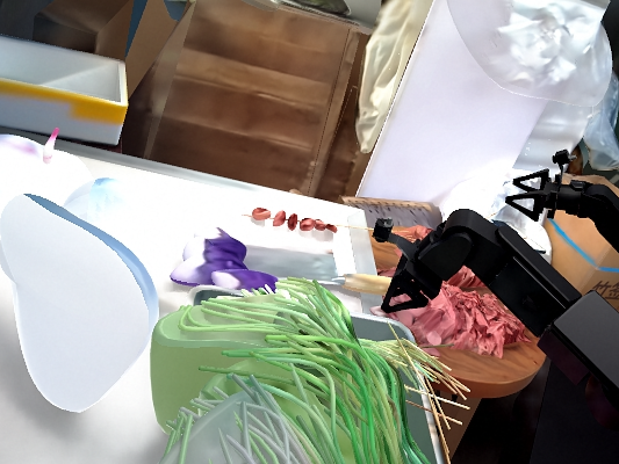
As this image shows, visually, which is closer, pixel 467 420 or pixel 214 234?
pixel 214 234

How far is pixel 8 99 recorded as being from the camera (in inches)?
63.67

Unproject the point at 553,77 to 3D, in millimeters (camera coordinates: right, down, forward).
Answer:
(613, -390, 1831)

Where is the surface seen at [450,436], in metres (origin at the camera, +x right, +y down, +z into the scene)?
(0.303, 0.443, 1.564)

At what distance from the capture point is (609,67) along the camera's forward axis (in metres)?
1.889

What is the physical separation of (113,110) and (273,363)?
3.588 ft

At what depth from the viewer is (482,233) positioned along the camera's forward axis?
1048mm

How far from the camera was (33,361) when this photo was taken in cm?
83.6

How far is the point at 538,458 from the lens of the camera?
1.419 m

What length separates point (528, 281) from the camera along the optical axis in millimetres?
1021

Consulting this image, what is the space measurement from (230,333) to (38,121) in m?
1.076

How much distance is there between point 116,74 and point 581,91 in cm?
121.3

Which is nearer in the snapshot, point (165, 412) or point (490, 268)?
point (165, 412)

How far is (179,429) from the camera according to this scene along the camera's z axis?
0.652 meters

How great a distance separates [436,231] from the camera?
110.6 centimetres

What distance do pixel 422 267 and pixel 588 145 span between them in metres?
1.224

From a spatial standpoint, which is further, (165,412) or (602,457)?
(602,457)
